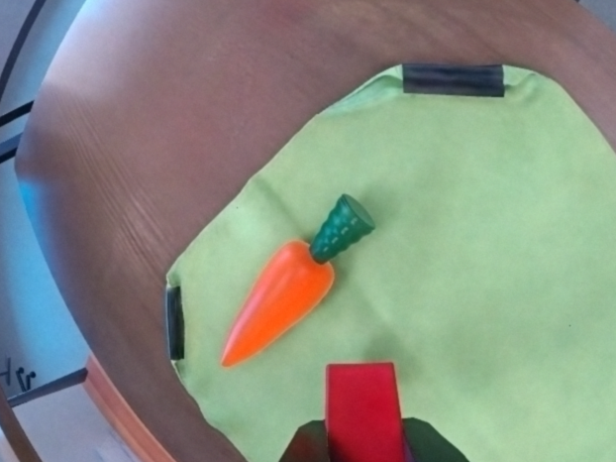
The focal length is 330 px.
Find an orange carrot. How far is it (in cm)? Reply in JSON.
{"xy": [300, 262], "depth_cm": 14.1}
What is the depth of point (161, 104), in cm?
20.0
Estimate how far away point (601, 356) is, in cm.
12.0
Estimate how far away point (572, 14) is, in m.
0.12
